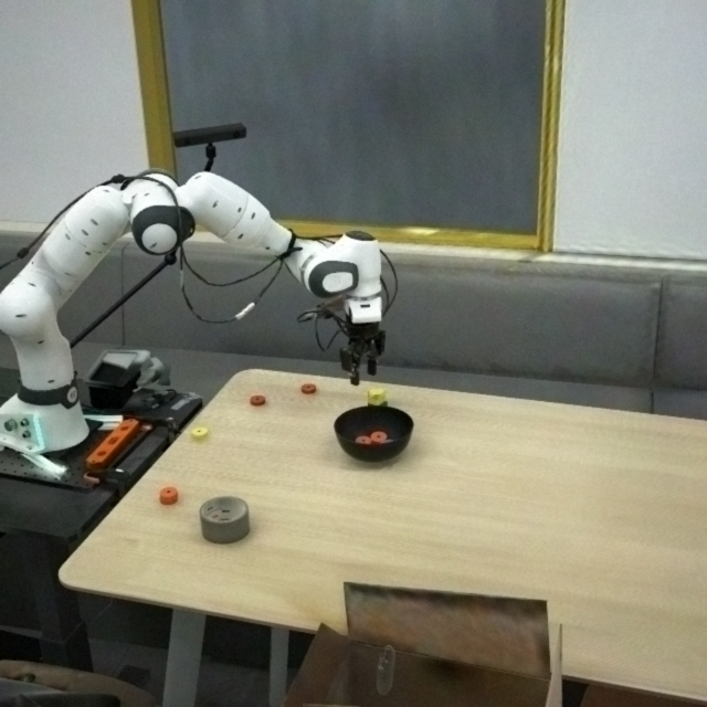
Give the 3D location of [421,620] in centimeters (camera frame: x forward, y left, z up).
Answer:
(185.1, -11.2, -43.8)

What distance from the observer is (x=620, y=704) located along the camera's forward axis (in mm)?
2092

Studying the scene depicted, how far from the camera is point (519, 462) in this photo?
238.0 centimetres

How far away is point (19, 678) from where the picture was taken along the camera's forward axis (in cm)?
220.2

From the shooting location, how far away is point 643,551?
2081 mm

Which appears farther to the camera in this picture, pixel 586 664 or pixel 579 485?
pixel 579 485

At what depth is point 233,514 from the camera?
2.21 metres

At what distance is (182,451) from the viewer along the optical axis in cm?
246.8

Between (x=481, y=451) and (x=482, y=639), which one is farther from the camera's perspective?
(x=481, y=451)

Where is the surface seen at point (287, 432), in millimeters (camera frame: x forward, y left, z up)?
(2529, 147, -177)

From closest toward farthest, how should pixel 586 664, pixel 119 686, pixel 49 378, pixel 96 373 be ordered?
pixel 586 664
pixel 119 686
pixel 49 378
pixel 96 373

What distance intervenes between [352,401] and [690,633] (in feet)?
3.36

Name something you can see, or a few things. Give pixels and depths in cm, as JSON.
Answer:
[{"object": "black bowl", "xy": [380, 418], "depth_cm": 249.1}, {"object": "spirit level", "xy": [107, 444], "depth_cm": 246.6}]

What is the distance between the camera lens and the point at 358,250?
241.4 cm

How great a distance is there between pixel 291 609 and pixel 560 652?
50.4 centimetres

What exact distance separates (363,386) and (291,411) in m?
0.21

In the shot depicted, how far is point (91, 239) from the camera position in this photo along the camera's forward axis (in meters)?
2.22

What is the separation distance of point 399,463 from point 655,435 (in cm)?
57.0
